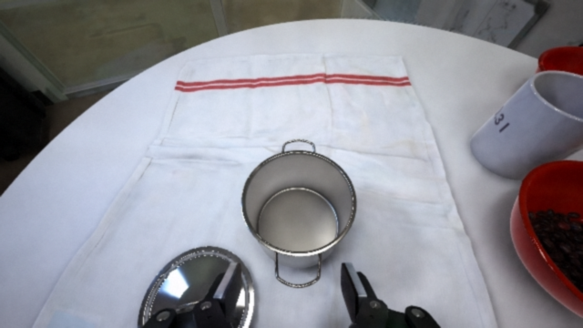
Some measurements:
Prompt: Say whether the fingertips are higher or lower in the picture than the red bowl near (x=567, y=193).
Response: lower

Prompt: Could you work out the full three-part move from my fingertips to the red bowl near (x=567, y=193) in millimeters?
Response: right: 293, then up: 37, then forward: 77

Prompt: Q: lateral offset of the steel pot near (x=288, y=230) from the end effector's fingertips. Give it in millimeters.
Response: left: 3

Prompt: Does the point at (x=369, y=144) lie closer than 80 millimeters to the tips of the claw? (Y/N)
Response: N

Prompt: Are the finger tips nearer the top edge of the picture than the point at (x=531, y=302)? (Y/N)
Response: Y

